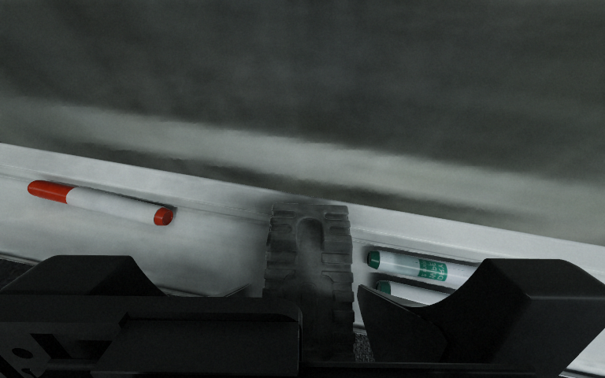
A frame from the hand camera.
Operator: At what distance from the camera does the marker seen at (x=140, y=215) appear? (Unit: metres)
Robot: roughly 0.197 m
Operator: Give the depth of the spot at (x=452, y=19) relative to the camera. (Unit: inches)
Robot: roughly 11.6 in
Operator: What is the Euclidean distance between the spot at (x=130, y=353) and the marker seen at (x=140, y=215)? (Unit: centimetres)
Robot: roughly 20.2 cm
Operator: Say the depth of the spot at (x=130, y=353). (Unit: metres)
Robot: roughly 0.033 m
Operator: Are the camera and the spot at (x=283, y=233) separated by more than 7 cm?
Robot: yes
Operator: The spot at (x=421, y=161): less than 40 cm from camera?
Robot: no
